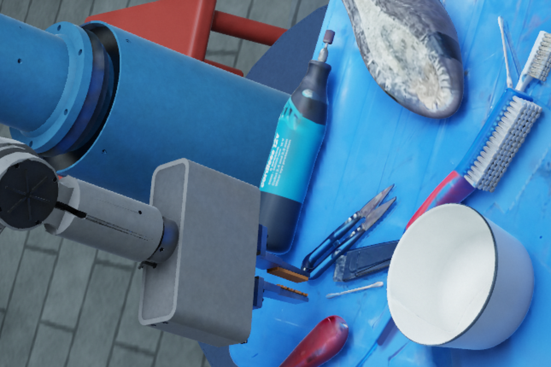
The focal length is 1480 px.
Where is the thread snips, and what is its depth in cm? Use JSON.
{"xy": [375, 212], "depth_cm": 129.7}
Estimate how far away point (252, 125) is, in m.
1.530
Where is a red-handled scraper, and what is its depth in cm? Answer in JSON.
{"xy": [317, 347], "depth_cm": 128.0}
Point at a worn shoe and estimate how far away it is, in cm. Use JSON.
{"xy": [397, 41], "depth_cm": 127.5}
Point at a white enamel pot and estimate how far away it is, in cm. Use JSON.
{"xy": [469, 259], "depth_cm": 119.4}
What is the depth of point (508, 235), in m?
1.141
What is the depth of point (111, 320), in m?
2.505
